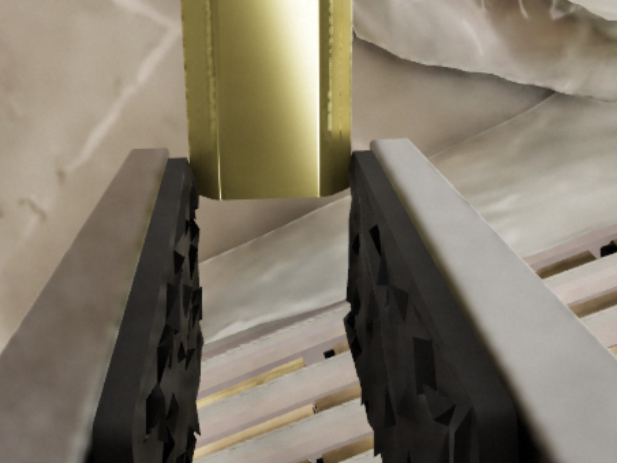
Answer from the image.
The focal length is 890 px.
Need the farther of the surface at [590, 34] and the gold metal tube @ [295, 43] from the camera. the surface at [590, 34]
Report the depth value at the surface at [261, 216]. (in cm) 27.6 centimetres
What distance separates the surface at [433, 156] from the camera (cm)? 27.3 centimetres
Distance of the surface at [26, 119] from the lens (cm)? 26.0 centimetres
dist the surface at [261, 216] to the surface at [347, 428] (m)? 0.090 metres
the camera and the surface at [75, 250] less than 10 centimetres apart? yes
